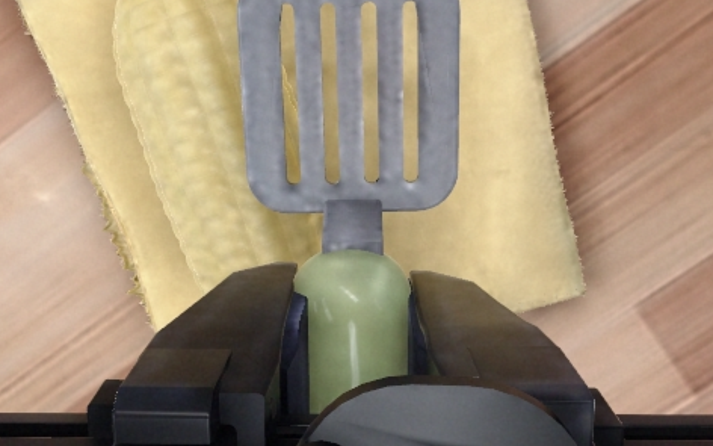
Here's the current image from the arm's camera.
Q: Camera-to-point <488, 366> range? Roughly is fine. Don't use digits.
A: nine centimetres
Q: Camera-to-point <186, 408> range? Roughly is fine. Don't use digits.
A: nine centimetres
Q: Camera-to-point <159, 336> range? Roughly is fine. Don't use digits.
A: eleven centimetres
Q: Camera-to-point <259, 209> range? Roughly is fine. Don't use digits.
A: seventeen centimetres
